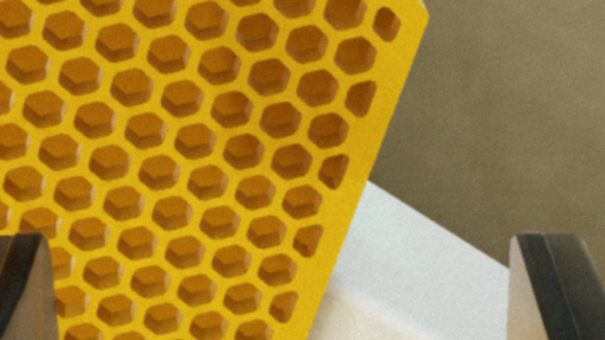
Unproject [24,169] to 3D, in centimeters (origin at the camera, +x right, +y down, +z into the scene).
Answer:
(-3.4, 0.0, 17.0)

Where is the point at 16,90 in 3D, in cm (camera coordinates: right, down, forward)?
(-3.3, -0.9, 16.1)

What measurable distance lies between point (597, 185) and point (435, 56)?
0.07m

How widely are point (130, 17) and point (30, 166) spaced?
24mm

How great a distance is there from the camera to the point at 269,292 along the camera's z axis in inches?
7.06

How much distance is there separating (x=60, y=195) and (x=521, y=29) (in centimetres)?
23.2

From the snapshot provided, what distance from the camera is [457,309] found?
207 mm

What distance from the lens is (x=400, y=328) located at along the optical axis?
19.3 centimetres

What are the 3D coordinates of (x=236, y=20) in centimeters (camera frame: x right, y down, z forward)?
(-0.8, -1.7, 16.0)

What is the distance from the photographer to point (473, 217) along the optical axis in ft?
1.35

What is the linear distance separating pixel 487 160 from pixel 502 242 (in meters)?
0.03

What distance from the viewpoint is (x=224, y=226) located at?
176mm

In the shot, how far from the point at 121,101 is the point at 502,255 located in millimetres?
270

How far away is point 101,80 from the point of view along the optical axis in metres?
0.16

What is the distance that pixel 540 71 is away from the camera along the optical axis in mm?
388

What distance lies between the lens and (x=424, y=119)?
392 mm

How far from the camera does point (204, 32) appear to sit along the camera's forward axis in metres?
0.16

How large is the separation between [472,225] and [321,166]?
0.24 meters
